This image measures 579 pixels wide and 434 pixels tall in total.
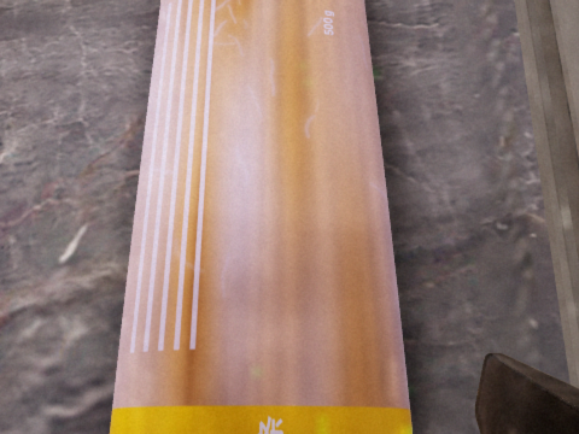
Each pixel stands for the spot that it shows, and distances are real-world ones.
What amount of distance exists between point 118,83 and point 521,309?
0.527 feet

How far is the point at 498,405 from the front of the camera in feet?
0.305

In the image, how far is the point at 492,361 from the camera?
95 mm

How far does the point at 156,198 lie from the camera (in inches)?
6.16

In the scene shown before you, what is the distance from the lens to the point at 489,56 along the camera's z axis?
21.1 cm

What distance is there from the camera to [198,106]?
0.166 meters

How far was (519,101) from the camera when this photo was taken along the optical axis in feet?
0.664

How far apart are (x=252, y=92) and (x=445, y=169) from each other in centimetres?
7.3

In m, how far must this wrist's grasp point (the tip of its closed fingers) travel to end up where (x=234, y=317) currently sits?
0.039

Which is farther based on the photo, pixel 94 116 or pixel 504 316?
pixel 94 116

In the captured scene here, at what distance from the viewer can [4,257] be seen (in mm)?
171

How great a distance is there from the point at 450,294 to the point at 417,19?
113 millimetres

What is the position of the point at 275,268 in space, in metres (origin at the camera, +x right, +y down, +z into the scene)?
(-0.004, 0.014, 0.144)

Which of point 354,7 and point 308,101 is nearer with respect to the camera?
point 308,101

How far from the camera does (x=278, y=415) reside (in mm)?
129

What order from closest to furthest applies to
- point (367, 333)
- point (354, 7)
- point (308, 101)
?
point (367, 333) → point (308, 101) → point (354, 7)

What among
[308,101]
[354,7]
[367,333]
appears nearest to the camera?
[367,333]

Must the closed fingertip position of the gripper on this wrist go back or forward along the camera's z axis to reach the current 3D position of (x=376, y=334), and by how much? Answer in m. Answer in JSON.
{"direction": "forward", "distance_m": 0.043}

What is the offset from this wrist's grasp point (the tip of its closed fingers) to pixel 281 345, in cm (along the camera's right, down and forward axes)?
(0.9, 0.2, 3.6)

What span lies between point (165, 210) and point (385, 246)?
6.4cm

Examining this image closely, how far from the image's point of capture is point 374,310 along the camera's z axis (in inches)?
5.69

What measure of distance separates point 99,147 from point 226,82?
55mm

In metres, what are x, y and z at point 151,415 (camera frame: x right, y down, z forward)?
(-0.034, 0.049, 0.130)

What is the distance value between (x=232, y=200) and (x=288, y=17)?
0.231ft

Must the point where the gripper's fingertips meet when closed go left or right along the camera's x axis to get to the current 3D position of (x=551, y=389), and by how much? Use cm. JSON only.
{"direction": "right", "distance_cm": 4.8}

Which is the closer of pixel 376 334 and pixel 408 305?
pixel 376 334

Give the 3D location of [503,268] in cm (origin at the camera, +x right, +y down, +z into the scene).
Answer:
(6.8, 1.6, 17.6)
